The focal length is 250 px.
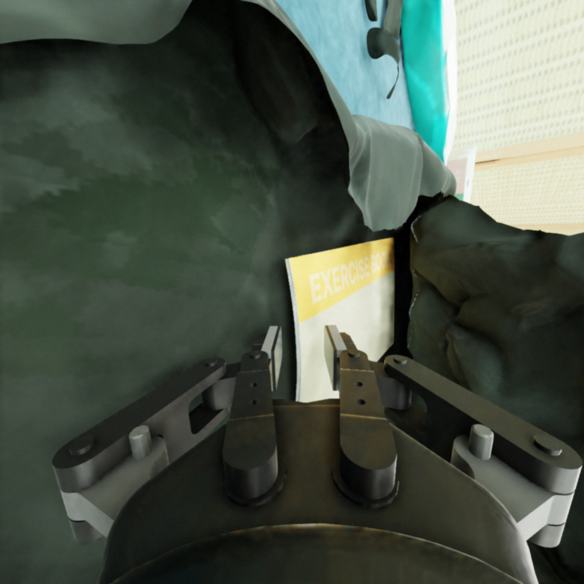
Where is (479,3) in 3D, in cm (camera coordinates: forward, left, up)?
(60.6, -45.7, 70.3)

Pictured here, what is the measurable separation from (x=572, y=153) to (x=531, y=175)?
0.380 ft

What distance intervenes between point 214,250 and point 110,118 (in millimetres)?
59

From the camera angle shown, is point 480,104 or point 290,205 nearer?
point 290,205

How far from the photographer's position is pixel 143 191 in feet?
0.317

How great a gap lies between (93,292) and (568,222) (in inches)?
57.94

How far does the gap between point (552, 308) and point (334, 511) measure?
0.177m

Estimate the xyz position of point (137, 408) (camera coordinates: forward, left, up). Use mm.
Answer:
(81, 50, -38)

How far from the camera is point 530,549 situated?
16.7cm

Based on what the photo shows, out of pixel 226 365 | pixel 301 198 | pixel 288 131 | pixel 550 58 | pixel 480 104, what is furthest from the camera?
pixel 480 104

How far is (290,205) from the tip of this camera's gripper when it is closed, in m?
0.090

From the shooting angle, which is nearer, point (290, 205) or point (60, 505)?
point (60, 505)

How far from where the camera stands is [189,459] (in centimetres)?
6.3

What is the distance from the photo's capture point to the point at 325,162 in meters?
0.186

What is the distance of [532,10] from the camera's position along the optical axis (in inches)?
22.51

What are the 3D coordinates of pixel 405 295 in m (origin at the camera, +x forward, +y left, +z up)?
(0.370, -0.169, -0.006)

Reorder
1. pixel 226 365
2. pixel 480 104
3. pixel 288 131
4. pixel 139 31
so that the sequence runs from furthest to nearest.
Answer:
pixel 480 104 → pixel 288 131 → pixel 226 365 → pixel 139 31

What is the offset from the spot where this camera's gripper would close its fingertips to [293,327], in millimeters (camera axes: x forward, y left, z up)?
(29, 6, 6)

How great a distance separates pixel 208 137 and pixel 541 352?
0.229 metres

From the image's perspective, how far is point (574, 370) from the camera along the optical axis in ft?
0.465

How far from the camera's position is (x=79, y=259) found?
8.2 centimetres

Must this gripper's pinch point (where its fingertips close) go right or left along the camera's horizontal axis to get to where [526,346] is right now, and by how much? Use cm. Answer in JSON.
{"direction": "right", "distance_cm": 14.8}

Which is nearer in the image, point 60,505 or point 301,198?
point 60,505

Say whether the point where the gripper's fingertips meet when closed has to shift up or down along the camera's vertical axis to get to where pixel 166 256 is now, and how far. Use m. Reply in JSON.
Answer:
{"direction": "up", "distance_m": 0.047}

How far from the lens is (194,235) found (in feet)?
0.372

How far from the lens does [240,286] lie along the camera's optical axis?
137 millimetres

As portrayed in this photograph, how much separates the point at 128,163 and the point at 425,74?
0.348 metres
